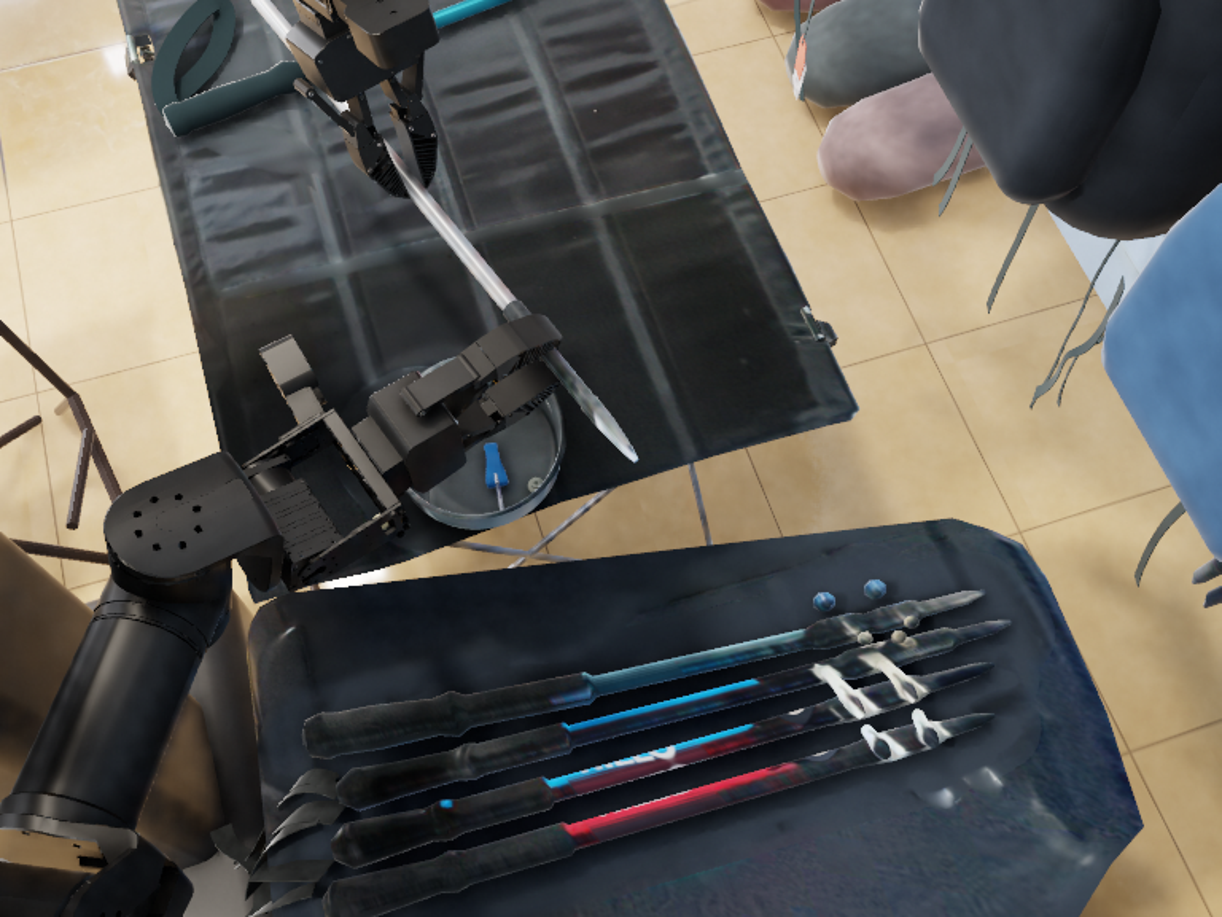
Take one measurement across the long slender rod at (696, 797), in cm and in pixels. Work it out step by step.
Physical size ≈ 58.0 cm
Opposite edges: (323, 907), (986, 713)
Apparent size = √((986 - 323)² + (907 - 713)²) = 691 px
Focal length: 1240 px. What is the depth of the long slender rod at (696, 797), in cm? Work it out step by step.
Distance from the camera = focal length · physical size / apparent size = 1240 · 58.0 / 691 = 104.1 cm
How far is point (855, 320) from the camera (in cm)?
179.7
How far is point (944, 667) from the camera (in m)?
1.116
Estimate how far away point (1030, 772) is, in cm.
107.6
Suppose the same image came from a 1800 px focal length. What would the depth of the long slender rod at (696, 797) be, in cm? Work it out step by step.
Distance from the camera = focal length · physical size / apparent size = 1800 · 58.0 / 691 = 151.1 cm
